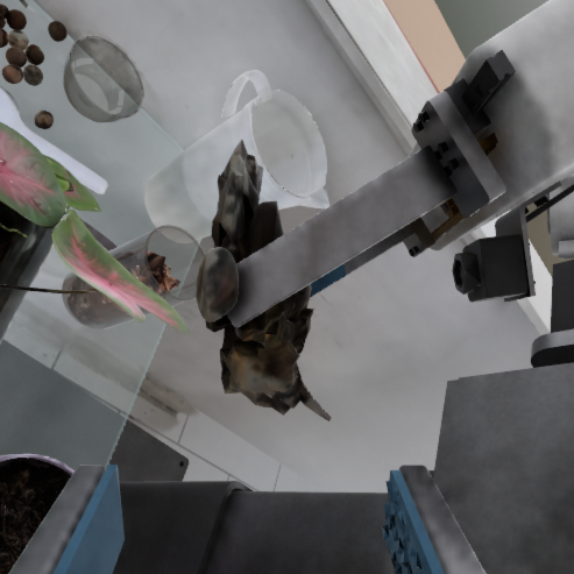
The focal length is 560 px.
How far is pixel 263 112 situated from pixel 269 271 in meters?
0.562

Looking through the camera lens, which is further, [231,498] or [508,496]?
[231,498]

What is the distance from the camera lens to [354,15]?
0.680 metres

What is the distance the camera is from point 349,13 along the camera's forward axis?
0.673 metres

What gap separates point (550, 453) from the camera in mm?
396

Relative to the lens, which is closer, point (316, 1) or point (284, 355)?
point (284, 355)

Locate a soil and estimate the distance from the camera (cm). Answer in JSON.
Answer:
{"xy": [22, 475], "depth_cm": 51.4}

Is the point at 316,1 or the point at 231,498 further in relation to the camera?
the point at 316,1

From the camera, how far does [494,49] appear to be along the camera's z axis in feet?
0.557

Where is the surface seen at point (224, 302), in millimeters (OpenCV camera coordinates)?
(-21, 5, 188)

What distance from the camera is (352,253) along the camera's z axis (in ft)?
0.661

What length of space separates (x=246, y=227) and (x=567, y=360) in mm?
359

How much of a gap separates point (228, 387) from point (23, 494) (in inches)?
15.30

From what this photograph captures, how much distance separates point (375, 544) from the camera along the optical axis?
459mm

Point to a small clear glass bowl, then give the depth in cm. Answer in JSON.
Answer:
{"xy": [103, 77], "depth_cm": 77.6}

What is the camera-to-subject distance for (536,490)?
38.4cm

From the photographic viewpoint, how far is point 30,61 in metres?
0.692

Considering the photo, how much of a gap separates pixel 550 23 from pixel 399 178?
0.060 m

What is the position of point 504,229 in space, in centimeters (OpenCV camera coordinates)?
(9.1, -2.3, 24.4)
